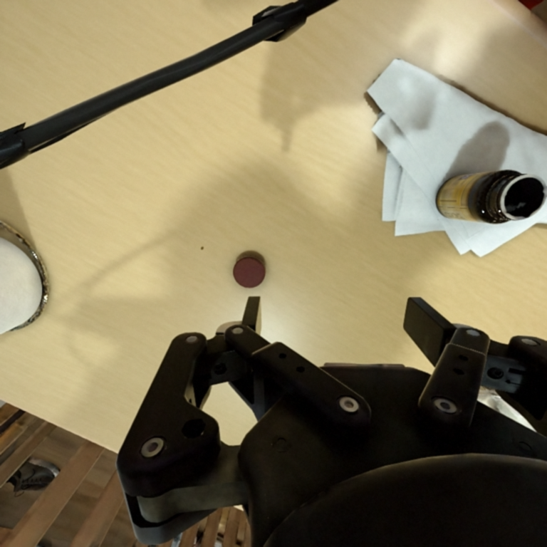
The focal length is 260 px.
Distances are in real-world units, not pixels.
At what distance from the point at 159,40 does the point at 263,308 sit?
0.314 meters

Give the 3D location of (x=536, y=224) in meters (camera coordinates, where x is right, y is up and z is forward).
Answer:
(0.308, 0.057, 0.309)

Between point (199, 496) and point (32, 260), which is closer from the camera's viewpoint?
point (199, 496)

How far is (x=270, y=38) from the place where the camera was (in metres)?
0.084

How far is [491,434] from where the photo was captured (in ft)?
0.230

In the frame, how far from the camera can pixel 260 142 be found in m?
0.295

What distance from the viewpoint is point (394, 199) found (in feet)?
1.003

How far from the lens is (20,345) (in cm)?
37.8

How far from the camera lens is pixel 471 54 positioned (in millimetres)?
266

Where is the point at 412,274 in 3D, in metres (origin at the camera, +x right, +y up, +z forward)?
(0.173, -0.001, 0.330)

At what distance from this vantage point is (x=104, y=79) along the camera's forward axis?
283 millimetres

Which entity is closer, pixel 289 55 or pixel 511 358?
pixel 511 358

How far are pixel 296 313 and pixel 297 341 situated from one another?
1.63 inches

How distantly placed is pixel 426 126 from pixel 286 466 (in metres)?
0.321

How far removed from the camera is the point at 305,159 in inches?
11.73

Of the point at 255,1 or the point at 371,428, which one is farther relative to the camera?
the point at 255,1

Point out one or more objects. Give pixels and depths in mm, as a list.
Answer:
- dark red bottle cap (248, 271): 324 mm
- dark pill bottle (454, 201): 258 mm
- wooden chair (90, 451): 562 mm

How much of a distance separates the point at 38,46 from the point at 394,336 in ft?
1.729
